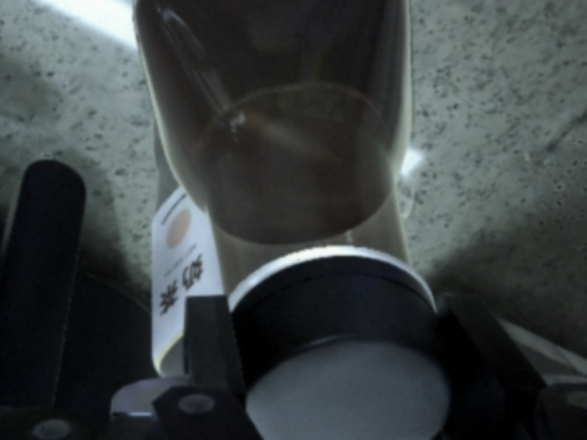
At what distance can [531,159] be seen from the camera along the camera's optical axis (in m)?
0.519

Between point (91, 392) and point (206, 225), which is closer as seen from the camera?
point (206, 225)

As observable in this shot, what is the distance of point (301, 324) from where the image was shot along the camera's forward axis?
150 mm

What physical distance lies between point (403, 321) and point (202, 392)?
0.040 meters

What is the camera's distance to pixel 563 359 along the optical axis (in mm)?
567

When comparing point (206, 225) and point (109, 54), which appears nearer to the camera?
point (206, 225)

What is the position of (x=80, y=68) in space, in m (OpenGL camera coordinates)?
(-0.101, 0.072, -0.450)

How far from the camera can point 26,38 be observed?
43.6 cm

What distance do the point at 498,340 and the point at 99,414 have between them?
13.19 inches

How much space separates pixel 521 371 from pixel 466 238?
415 mm

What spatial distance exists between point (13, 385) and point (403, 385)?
25.3 centimetres

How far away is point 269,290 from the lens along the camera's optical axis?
0.521ft

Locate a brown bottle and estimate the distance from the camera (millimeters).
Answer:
(275, 144), 185 millimeters

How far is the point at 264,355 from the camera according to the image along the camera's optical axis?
151mm

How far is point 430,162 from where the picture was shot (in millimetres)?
513

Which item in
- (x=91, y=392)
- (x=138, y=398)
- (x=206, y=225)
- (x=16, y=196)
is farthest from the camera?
(x=91, y=392)

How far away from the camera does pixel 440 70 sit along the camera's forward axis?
0.475m

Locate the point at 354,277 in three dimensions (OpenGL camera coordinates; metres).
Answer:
(0.010, -0.009, -0.156)
